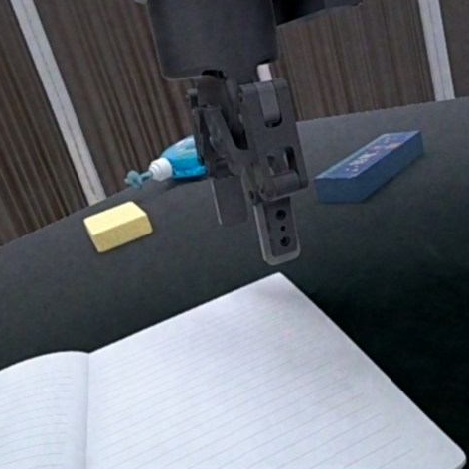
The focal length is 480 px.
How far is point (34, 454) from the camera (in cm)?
23.6
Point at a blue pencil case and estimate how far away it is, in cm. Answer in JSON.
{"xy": [369, 175], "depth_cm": 51.0}
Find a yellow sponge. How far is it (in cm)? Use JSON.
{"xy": [110, 226], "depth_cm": 57.2}
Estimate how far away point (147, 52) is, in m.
1.214
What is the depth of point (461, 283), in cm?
30.6
